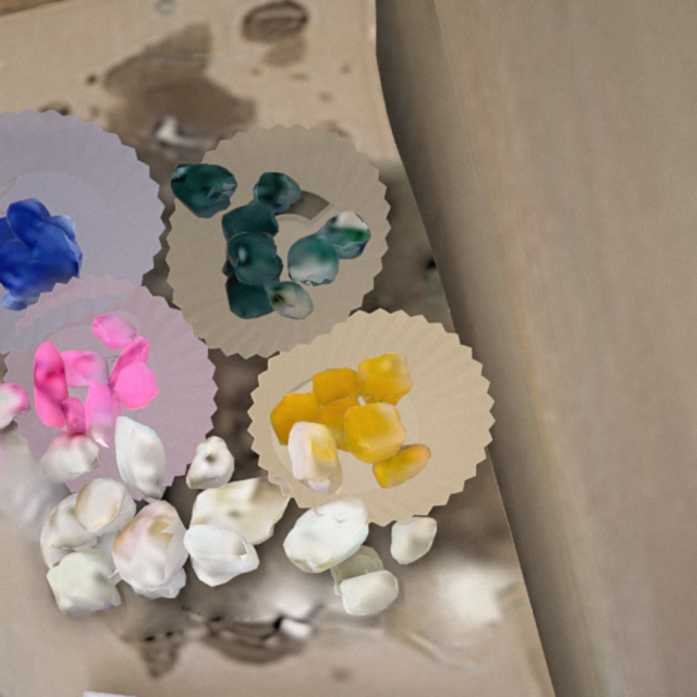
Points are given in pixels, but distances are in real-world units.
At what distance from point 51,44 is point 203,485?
0.554ft

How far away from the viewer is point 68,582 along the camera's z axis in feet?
2.576

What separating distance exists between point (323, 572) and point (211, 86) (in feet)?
0.569

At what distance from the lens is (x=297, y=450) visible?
2.586 ft

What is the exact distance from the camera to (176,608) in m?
0.806

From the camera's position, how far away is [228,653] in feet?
2.631

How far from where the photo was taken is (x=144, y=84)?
33.49 inches

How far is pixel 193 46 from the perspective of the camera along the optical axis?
2.799ft

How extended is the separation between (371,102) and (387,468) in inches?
5.18

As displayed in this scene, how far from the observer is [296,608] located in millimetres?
804

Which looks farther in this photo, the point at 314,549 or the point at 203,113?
the point at 203,113

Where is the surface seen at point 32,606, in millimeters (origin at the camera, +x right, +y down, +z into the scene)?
(-104, 85, 809)

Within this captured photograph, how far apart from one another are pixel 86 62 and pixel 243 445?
14.7 centimetres

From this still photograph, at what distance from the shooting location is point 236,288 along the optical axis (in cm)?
81.4

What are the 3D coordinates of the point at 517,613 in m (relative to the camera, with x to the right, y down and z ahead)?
(0.055, 0.086, 0.800)

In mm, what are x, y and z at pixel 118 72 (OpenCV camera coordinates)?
(-80, -95, 852)

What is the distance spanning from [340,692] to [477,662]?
45mm

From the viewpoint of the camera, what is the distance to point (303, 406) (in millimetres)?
802

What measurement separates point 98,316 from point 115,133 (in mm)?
70

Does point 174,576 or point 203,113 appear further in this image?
point 203,113
